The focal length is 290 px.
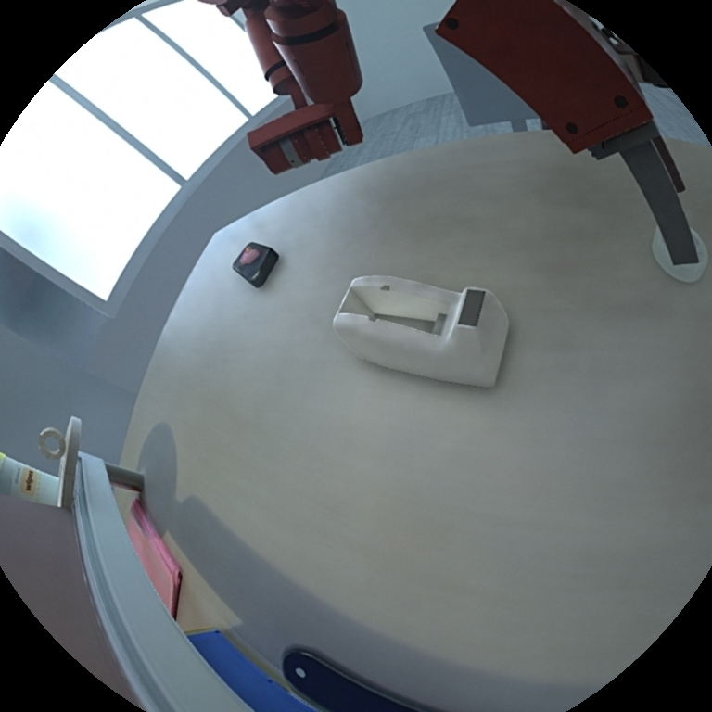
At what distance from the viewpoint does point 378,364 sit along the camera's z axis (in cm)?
21.2

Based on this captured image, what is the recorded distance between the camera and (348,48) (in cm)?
13.0

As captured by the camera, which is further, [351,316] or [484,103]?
[484,103]

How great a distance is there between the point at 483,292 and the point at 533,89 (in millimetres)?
100

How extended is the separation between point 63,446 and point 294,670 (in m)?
0.365

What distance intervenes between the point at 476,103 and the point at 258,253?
3.316 feet

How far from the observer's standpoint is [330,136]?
258 mm

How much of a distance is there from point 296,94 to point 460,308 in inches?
12.84

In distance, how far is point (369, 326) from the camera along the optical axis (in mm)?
171

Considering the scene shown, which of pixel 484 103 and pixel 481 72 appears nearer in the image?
pixel 481 72

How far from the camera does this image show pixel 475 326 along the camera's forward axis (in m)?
0.128

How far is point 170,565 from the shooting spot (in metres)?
0.235

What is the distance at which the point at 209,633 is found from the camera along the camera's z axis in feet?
0.523

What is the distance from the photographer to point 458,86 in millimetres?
639

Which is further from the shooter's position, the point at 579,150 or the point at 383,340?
the point at 383,340

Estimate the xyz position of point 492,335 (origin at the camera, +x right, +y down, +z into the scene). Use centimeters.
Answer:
(7.4, -1.1, 14.2)

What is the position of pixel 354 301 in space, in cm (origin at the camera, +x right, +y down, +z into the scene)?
(-0.1, -3.9, 20.1)
